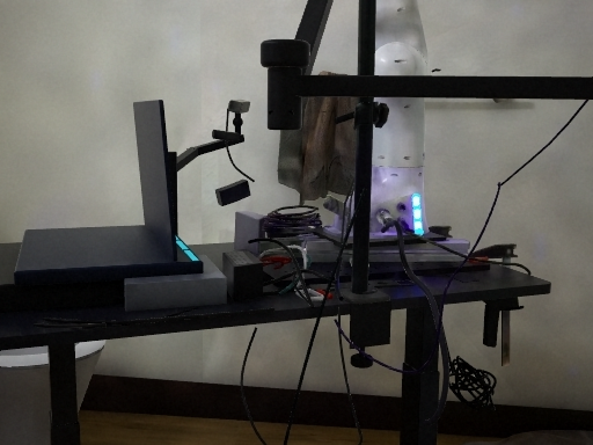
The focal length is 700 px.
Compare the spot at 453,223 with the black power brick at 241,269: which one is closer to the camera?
The black power brick at 241,269
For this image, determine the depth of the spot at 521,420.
2.30 meters
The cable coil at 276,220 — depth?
1.45 meters
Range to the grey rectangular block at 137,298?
1.09 meters
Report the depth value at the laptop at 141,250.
1.23 meters
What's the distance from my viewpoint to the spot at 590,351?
2.24 meters
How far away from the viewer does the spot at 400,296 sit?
1.20 meters
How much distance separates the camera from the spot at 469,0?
2.12 meters
